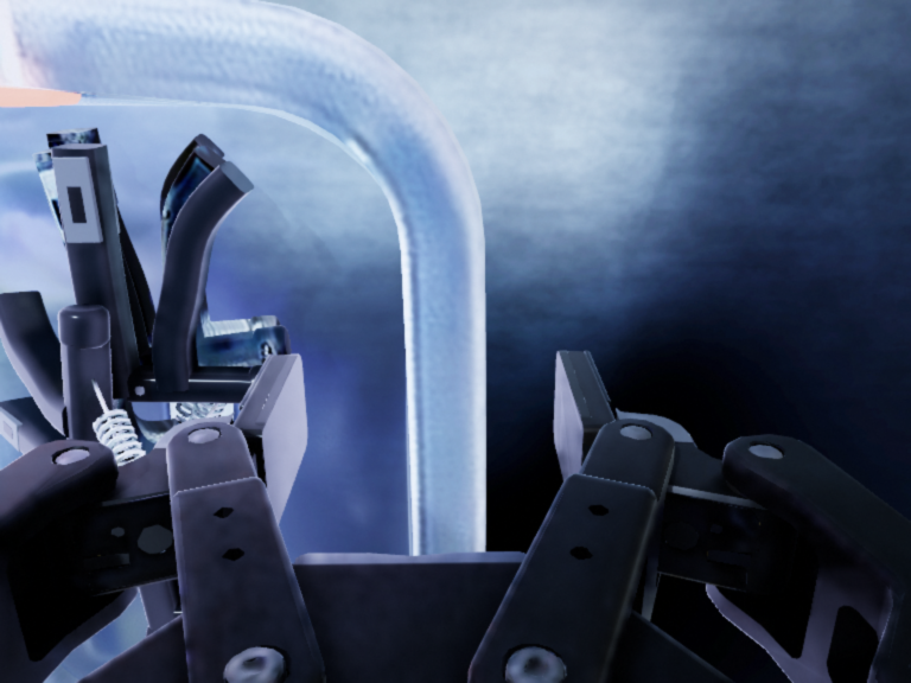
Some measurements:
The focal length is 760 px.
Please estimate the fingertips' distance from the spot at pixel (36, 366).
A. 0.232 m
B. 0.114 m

A

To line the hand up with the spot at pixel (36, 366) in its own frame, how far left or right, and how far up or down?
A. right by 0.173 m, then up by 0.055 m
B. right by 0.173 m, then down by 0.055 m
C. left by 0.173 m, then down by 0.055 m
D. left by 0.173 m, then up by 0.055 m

C

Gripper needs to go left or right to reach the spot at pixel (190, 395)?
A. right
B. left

B

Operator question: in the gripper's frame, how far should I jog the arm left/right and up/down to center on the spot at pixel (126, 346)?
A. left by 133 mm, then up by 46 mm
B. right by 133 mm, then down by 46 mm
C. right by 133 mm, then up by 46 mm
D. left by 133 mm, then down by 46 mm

D

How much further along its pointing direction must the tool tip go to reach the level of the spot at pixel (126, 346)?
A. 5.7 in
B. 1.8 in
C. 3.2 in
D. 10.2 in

A

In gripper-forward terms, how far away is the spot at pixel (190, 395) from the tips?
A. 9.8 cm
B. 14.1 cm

B

